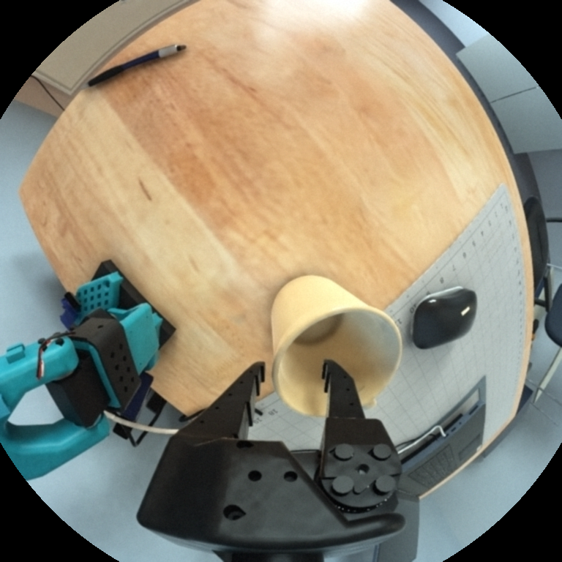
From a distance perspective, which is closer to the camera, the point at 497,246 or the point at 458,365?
the point at 497,246

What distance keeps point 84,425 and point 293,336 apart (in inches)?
4.85

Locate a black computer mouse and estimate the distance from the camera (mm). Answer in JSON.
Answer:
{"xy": [431, 315], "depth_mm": 199}

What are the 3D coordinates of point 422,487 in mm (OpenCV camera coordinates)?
(381, 556, 325)

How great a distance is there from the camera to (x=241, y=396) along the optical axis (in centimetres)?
8.3

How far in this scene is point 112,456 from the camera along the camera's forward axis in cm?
15.5

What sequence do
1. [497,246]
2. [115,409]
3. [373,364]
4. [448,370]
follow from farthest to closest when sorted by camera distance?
1. [448,370]
2. [497,246]
3. [373,364]
4. [115,409]

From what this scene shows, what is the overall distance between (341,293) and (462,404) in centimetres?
42.7

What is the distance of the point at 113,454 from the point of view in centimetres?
15.9

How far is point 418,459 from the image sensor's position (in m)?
0.260

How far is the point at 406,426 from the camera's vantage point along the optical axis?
0.280m

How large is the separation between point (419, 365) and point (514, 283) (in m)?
0.252

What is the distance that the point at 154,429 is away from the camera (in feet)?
0.564

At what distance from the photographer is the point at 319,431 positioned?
0.254m

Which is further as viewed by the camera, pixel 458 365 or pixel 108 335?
pixel 458 365

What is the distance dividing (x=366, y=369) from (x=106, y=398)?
16.9 centimetres

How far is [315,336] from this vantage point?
0.209 metres

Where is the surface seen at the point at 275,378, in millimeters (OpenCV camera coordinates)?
(-3, 52, 112)
